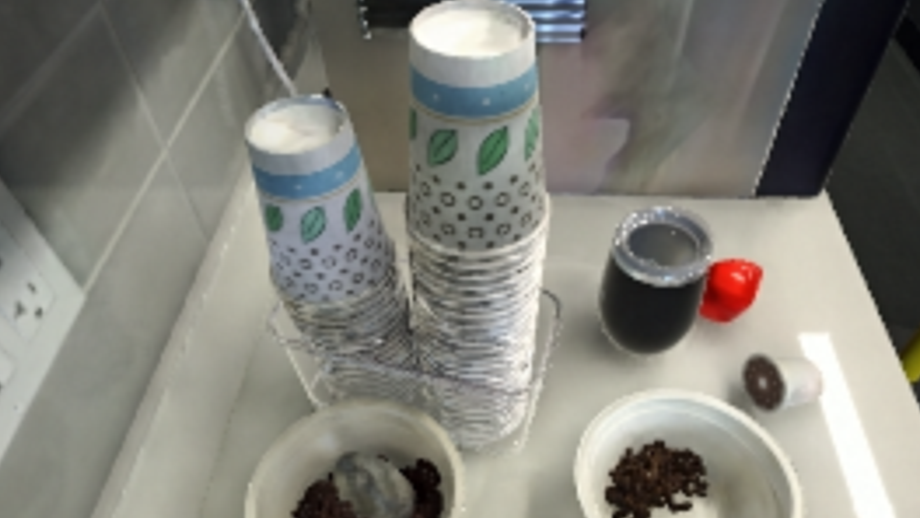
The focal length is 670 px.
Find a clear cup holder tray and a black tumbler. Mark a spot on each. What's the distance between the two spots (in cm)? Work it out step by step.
Clear cup holder tray: pixel (372, 379), depth: about 51.1 cm
Black tumbler: pixel (627, 292), depth: about 54.1 cm
Gap in the image plane: about 21.3 cm
Depth gap = 54.1 - 51.1 = 3.0 cm
Distance = sqrt(gap in the image plane^2 + depth gap^2) = sqrt(21.3^2 + 3.0^2) = 21.5 cm
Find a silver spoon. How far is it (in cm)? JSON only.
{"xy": [390, 505], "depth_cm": 50.3}
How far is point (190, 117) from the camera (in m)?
0.523
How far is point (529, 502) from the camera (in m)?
0.523
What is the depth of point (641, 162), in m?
0.717
